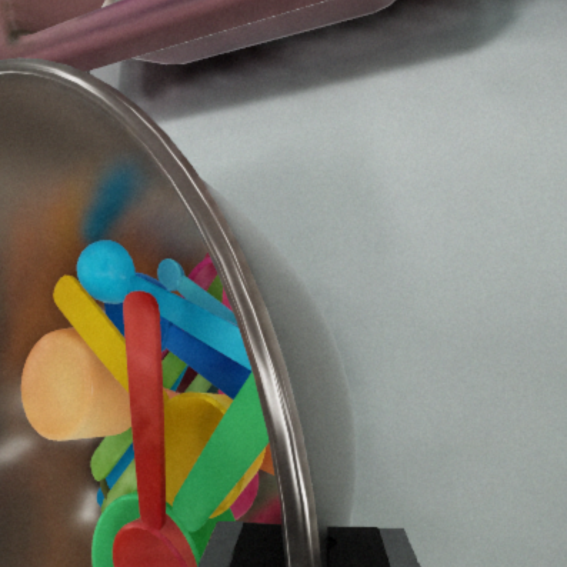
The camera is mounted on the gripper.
Q: For my depth test, please say which of the surface at (2, 256) and the surface at (324, 379) is the farther object.
A: surface at (2, 256)
Q: Given the surface at (206, 463) and the surface at (87, 352), return the one closer to the camera.
A: surface at (206, 463)
Q: Depth comparison between the surface at (437, 9) and the surface at (234, 92): which is farther?
A: surface at (234, 92)
Q: How far are the surface at (2, 256) and the surface at (437, 9) from each other? Give it in inches. Number only.
A: 9.0
